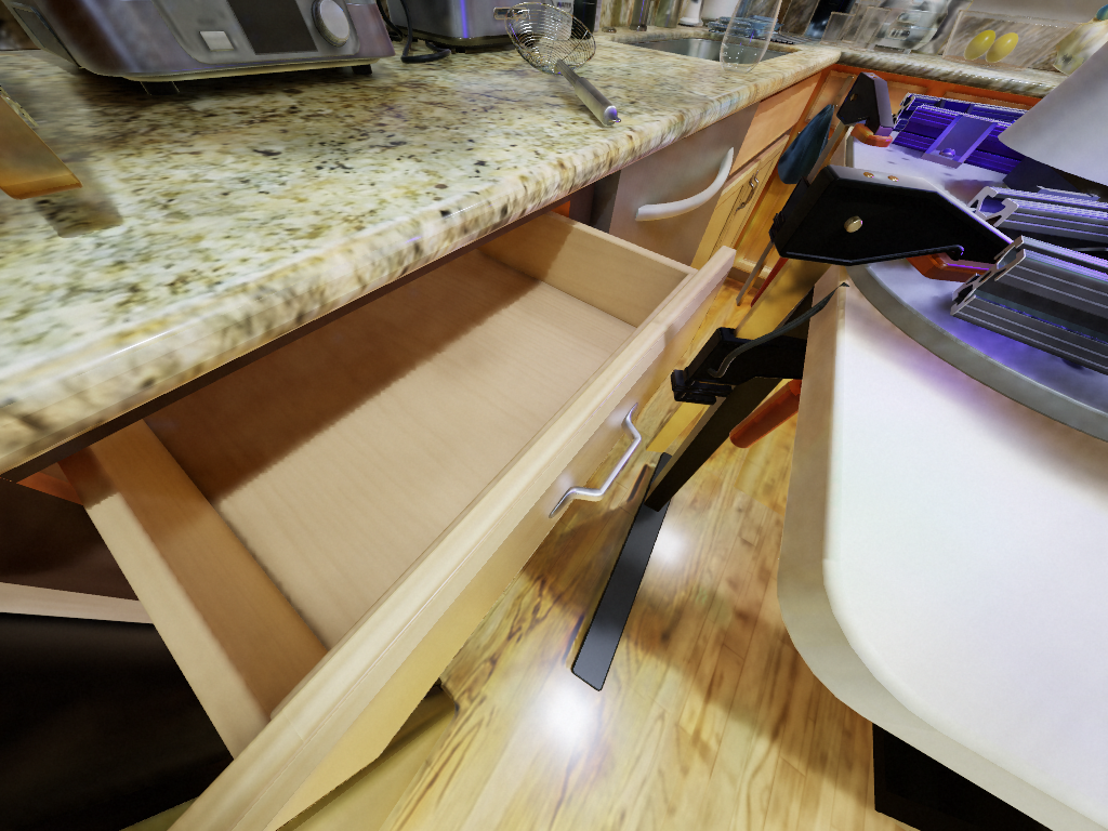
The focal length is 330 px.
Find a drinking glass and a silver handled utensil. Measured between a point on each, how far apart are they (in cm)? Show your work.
Drinking glass: pixel (754, 28), depth ≈ 58.4 cm
Silver handled utensil: pixel (587, 91), depth ≈ 37.7 cm
Difference in the image plane ≈ 45.4 cm
Depth difference = 58.4 - 37.7 = 20.7 cm
Straight-line distance = √(difference in the image plane² + depth difference²) = √(45.4² + 20.7²) = 49.9 cm
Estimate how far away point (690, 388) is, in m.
0.238
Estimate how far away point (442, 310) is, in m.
0.415
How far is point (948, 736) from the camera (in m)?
0.063
